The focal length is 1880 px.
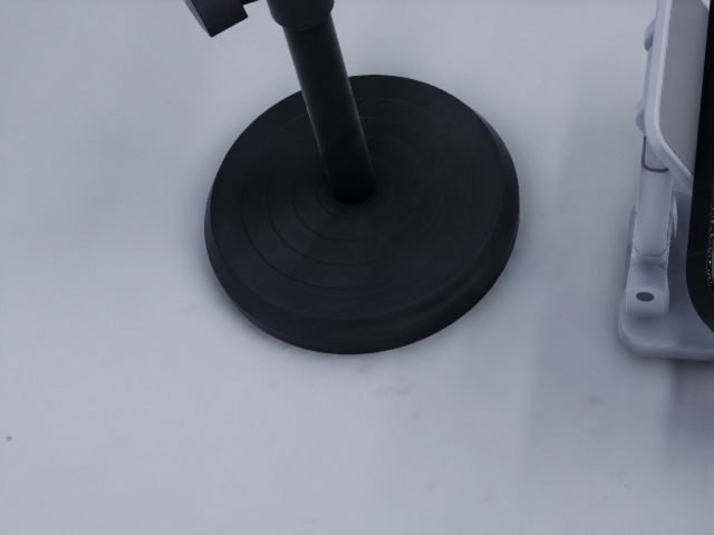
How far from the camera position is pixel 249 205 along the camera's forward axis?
0.676m

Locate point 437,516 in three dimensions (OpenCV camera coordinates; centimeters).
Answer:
(2.7, 8.2, 61.8)

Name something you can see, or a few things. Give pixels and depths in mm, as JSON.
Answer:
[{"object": "black phone stand", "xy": [377, 242], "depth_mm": 657}]

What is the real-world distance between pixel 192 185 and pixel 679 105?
0.741 ft

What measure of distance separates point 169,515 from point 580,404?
0.144 meters

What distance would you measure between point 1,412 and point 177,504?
3.08 inches

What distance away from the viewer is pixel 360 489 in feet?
2.062

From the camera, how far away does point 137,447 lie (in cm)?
65.1

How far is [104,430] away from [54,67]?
0.560 feet

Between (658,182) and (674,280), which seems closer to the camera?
(658,182)

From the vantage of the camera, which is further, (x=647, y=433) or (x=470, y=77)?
(x=470, y=77)

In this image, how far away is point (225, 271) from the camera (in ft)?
2.185

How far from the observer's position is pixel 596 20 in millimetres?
721

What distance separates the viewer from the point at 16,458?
2.155ft

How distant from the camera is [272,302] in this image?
653 mm

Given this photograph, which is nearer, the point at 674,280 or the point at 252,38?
the point at 674,280

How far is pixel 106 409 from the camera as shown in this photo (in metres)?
0.662

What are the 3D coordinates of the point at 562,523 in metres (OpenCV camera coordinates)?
(0.067, 0.083, 0.610)
